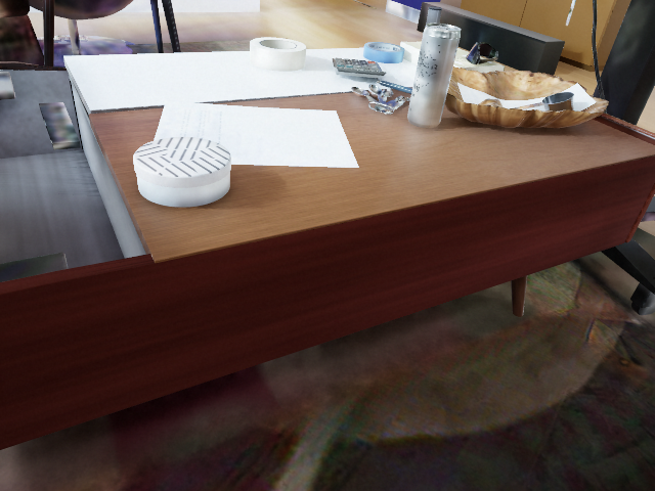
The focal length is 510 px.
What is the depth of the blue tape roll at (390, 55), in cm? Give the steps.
True span: about 9.3 cm
Edges: (363, 52), (404, 52)
Span in pixels = 404 - 363 = 41 px
Depth = focal length * true span / span in pixels = 510 * 9.3 / 41 = 115.7 cm
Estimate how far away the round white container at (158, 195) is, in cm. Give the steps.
True span: about 10.0 cm
Edges: (139, 192), (229, 189)
Span in pixels = sqrt((229 - 139)^2 + (192 - 189)^2) = 90 px
Depth = focal length * true span / span in pixels = 510 * 10.0 / 90 = 56.7 cm
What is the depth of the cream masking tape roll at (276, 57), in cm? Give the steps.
True span: about 11.4 cm
Edges: (249, 54), (306, 54)
Span in pixels = 306 - 249 = 57 px
Depth = focal length * true span / span in pixels = 510 * 11.4 / 57 = 102.0 cm
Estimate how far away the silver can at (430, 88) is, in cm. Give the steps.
True span: about 15.8 cm
Edges: (423, 127), (444, 23)
Span in pixels = sqrt((444 - 423)^2 + (127 - 23)^2) = 106 px
Depth = focal length * true span / span in pixels = 510 * 15.8 / 106 = 76.0 cm
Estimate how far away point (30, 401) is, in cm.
50.2
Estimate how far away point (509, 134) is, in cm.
86.5
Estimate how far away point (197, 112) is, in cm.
80.3
